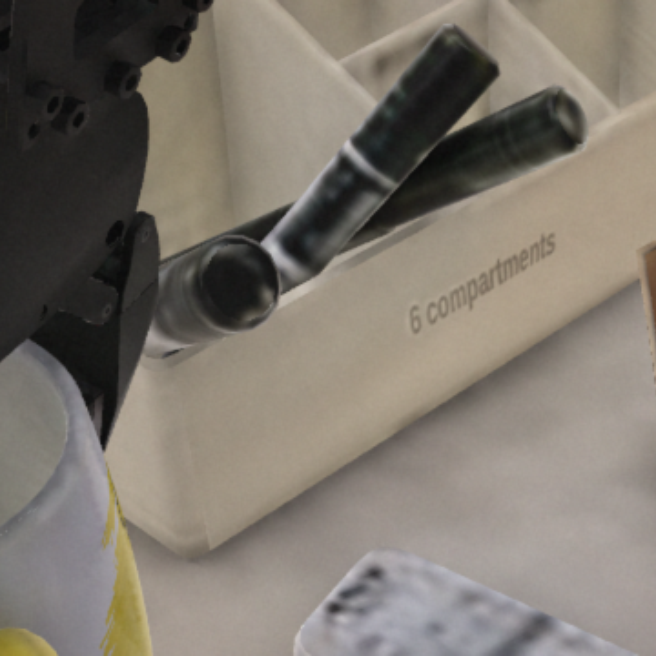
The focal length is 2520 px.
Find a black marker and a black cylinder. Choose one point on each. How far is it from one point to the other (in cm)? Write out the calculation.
Black marker: pixel (212, 297), depth ≈ 57.0 cm
Black cylinder: pixel (359, 177), depth ≈ 62.1 cm
Gap in the image plane ≈ 4.3 cm
Depth gap = 62.1 - 57.0 = 5.1 cm
Straight-line distance = √(gap in the image plane² + depth gap²) = √(4.3² + 5.1²) = 6.7 cm
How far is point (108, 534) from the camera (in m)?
0.456
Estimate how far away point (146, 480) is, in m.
0.626
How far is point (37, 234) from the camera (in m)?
0.409
